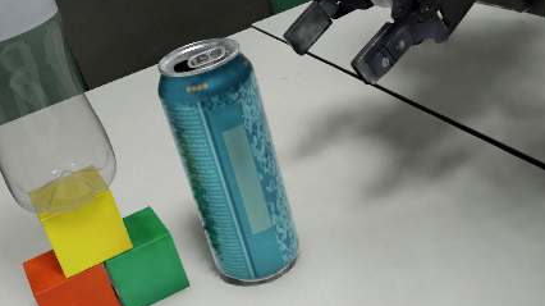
the blue can at x=207, y=74 distance from viewpoint: 462 mm
sensor-to-green block at x=151, y=238 distance: 527 mm
the clear bottle at x=64, y=167 distance to camera: 466 mm
the spot at pixel x=74, y=5 depth beyond the spot at pixel x=360, y=272: 1430 mm
depth reading for the spot at pixel x=289, y=241: 531 mm
the spot at pixel x=183, y=39 range from camera: 2031 mm
